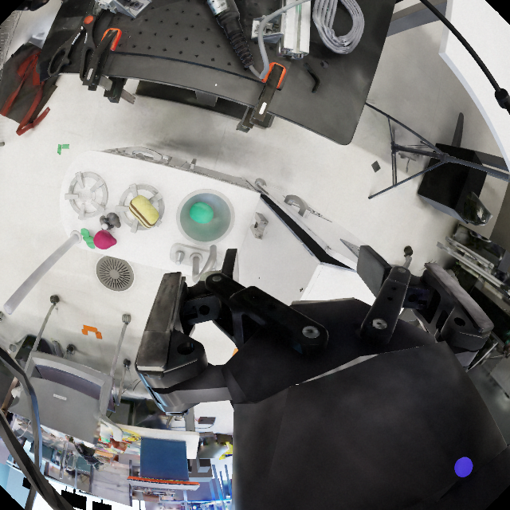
gripper advance to level with the door seen at <293, 204>: 42.4cm
TCP vertical move in camera frame for the surface at <293, 271>: Down
tool-frame planar gripper move to the surface at <135, 54>: Left by 21.2cm, up by 24.5cm
camera range to the surface at <135, 54>: 23.4cm
the surface at <268, 249> depth estimate: 50.3cm
